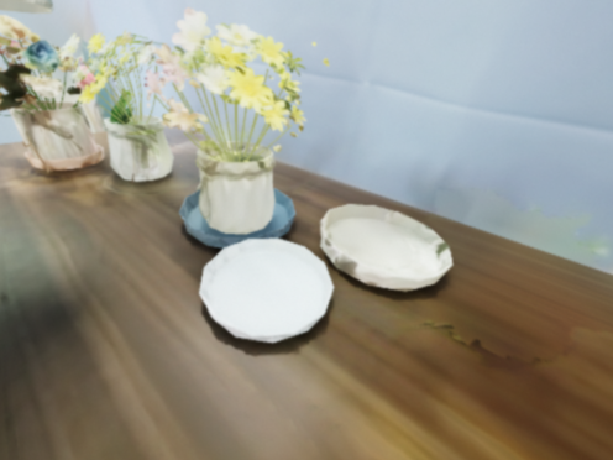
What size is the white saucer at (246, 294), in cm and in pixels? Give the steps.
True span ≈ 10.9 cm
Edge pixels: (201, 279), (329, 299)
Span in pixels = √((329 - 201)² + (299 - 279)²) = 130 px
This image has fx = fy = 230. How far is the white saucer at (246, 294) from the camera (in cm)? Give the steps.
Depth = focal length × true span / span in pixels = 230 × 10.9 / 130 = 19.3 cm
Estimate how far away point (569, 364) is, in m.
0.169
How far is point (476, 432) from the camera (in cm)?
13.3
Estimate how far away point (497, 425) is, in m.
0.136
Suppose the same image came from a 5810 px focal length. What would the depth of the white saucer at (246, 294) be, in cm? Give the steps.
Depth = focal length × true span / span in pixels = 5810 × 10.9 / 130 = 487.1 cm
